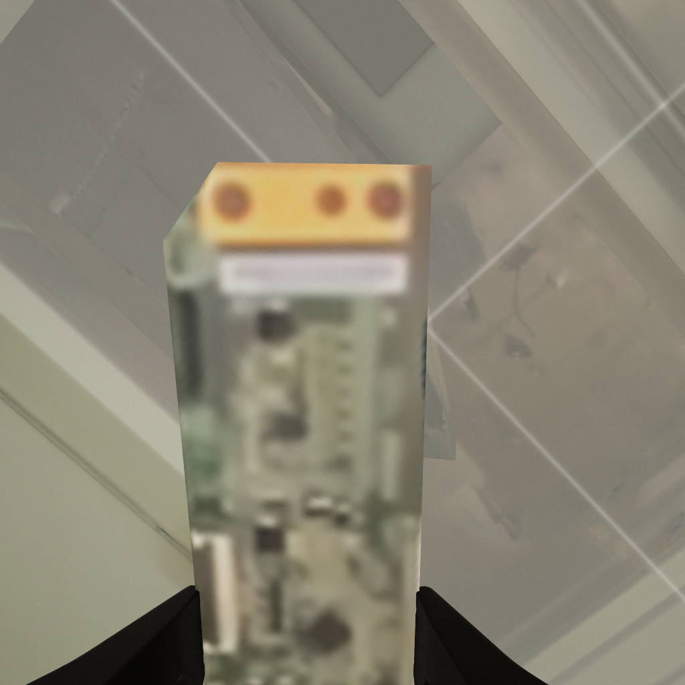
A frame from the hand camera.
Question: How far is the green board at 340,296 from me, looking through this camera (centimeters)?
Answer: ~8.3 centimeters

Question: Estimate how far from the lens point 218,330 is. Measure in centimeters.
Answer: ~8.4 centimeters

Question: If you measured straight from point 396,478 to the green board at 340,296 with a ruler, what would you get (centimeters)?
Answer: ~3.1 centimeters

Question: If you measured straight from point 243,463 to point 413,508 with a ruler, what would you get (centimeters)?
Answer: ~2.8 centimeters

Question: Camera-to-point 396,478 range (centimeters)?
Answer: ~9.0 centimeters

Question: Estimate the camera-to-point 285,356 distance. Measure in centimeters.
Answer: ~8.5 centimeters

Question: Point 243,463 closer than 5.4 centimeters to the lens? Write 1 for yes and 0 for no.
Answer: 0

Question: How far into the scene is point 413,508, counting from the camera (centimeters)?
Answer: ~9.1 centimeters

